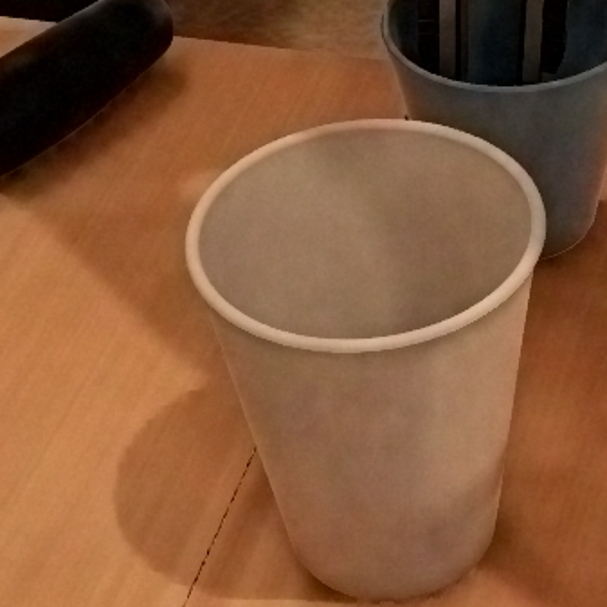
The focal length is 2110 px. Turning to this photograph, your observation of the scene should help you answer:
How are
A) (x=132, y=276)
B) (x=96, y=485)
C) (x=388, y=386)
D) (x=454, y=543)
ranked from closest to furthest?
(x=388, y=386) → (x=454, y=543) → (x=96, y=485) → (x=132, y=276)

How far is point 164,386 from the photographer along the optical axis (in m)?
0.663

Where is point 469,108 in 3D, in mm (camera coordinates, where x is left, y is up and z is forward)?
(-50, 59, 641)

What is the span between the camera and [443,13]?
2.151 feet

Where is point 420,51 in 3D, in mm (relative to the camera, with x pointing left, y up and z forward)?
(-37, 79, 666)

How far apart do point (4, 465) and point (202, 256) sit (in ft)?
0.444

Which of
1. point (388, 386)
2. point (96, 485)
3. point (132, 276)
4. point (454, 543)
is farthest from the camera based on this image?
point (132, 276)

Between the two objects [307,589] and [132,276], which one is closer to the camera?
[307,589]

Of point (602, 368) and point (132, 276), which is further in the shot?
point (132, 276)

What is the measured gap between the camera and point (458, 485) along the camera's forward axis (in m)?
0.552

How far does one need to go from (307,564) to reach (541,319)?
131mm

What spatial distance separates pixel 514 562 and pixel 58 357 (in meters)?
0.172

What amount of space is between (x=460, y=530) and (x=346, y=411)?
0.223ft

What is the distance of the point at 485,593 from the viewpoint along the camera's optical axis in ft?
1.916

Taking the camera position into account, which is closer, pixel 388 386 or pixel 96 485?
pixel 388 386

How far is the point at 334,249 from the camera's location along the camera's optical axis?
58.7 cm

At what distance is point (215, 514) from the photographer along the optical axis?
61.7cm

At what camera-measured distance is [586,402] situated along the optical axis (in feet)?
2.103

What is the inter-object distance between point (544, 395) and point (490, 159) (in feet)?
0.375

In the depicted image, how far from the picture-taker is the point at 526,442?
630mm

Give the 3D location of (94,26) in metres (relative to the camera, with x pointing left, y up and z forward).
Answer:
(0.075, 0.099, 0.764)

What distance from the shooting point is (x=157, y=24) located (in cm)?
77.7

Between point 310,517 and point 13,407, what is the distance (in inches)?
5.38
